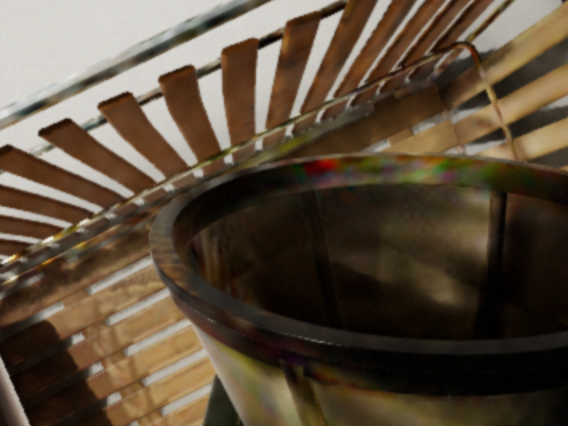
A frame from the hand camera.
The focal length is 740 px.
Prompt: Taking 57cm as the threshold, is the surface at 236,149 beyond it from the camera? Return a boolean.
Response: false

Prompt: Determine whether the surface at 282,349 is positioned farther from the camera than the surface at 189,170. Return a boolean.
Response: false

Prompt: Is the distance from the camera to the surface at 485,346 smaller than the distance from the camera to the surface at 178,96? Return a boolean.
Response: true

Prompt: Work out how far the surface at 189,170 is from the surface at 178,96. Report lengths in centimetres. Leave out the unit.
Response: 6.4

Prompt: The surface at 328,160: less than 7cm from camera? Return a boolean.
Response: false

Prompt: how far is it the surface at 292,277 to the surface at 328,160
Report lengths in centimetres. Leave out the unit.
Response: 2.8

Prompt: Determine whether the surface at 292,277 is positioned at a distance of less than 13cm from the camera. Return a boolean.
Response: false

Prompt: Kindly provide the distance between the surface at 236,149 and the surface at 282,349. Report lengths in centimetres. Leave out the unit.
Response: 14.4

